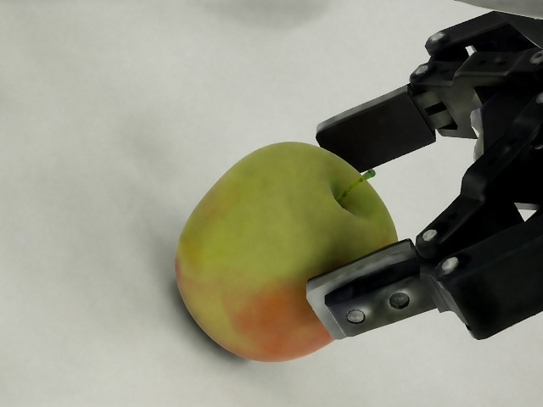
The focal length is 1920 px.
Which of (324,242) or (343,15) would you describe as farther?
(343,15)

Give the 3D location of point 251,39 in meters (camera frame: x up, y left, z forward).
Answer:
(0.070, 0.008, 0.815)

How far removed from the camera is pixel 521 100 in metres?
0.61

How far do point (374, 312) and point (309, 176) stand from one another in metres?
0.06

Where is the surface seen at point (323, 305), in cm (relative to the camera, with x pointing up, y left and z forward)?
(-3.1, -1.6, 59.2)

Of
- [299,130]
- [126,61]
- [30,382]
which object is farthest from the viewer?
[299,130]

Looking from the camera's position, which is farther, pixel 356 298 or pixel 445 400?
pixel 445 400

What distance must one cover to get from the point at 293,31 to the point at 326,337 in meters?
0.26

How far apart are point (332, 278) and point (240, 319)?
42 millimetres

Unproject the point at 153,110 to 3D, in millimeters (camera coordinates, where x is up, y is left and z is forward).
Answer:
(34, 44, 714)

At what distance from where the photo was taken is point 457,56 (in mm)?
665

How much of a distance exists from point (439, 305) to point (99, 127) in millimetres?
161

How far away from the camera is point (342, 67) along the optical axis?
86.4cm

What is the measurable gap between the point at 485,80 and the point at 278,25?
9.13 inches

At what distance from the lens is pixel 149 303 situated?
62.7cm

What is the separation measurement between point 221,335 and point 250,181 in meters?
0.05

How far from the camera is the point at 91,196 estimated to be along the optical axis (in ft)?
2.11

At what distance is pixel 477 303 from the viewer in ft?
1.83

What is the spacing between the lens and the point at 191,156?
0.71 metres

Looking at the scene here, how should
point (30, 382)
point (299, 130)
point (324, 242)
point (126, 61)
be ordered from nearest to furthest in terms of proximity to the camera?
point (30, 382) → point (324, 242) → point (126, 61) → point (299, 130)

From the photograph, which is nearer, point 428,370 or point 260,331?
point 260,331

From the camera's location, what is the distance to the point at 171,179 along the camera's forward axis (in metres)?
0.69

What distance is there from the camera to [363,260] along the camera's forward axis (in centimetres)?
58.6
